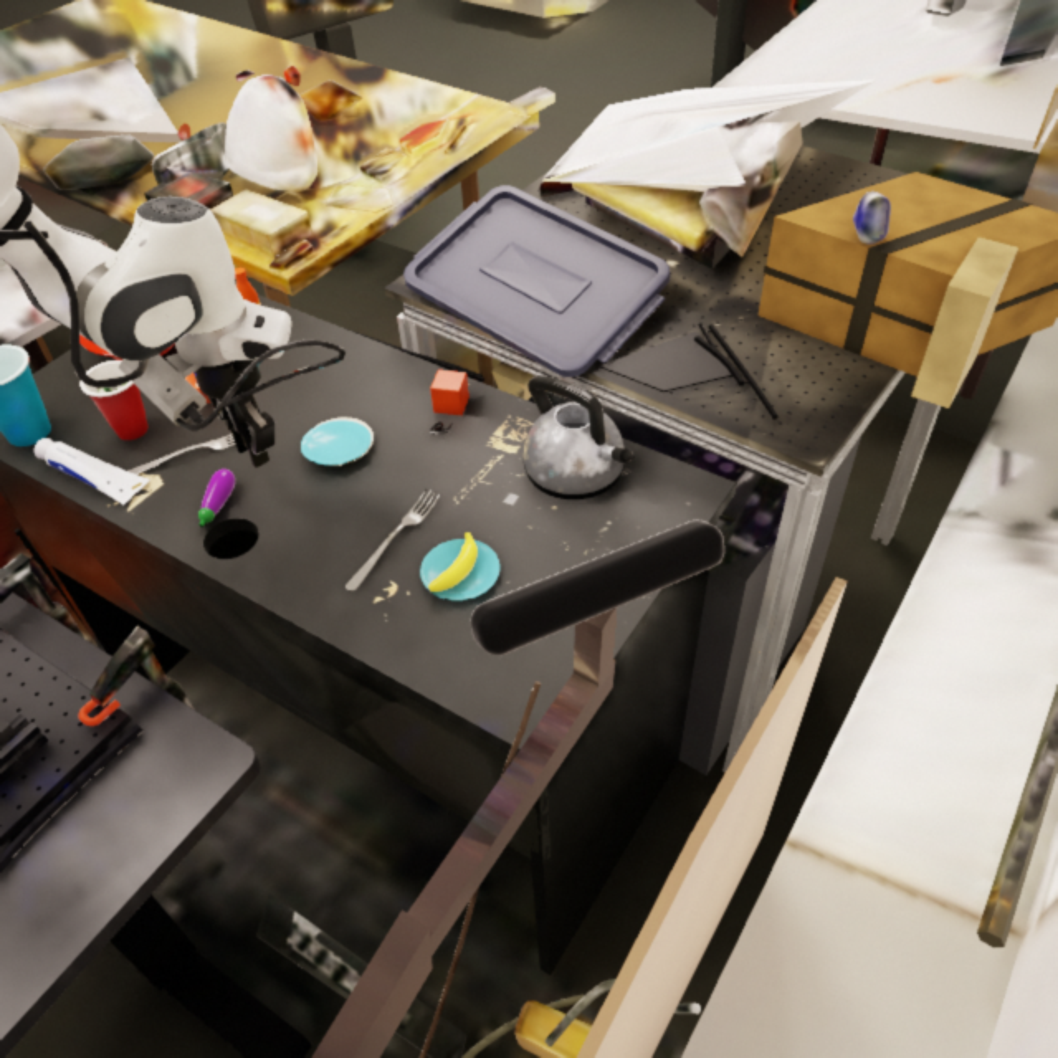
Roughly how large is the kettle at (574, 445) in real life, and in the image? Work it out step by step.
Actual size: about 15.2 cm
Opposite edges: (574, 385), (574, 498)
Size in the image = 498 - 385 = 113 px
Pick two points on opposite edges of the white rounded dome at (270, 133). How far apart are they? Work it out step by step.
Actual size: about 16.1 cm
Opposite edges: (225, 143), (310, 125)
Size in the image = sqrt((310 - 225)^2 + (143 - 125)^2) = 87 px
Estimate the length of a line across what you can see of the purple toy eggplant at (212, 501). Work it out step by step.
Actual size: about 9.1 cm
Opposite edges: (200, 527), (229, 469)
Size in the image = sqrt((229 - 200)^2 + (527 - 469)^2) = 65 px
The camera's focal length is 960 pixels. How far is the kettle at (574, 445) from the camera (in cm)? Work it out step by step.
Depth = focal length * actual size / size in the image = 960 * 15.2 / 113 = 129.1 cm
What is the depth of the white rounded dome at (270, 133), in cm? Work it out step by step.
Depth = focal length * actual size / size in the image = 960 * 16.1 / 87 = 177.7 cm
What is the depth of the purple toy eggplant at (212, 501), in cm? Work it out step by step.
Depth = focal length * actual size / size in the image = 960 * 9.1 / 65 = 134.4 cm
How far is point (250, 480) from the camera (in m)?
1.339
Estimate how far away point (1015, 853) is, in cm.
89.4
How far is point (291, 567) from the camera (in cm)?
122.8
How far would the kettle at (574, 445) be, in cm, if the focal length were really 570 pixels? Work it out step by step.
Depth = focal length * actual size / size in the image = 570 * 15.2 / 113 = 76.7 cm
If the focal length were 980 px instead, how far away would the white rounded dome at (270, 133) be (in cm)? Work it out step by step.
Depth = focal length * actual size / size in the image = 980 * 16.1 / 87 = 181.4 cm
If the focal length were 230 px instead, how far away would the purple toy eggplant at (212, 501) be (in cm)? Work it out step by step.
Depth = focal length * actual size / size in the image = 230 * 9.1 / 65 = 32.2 cm
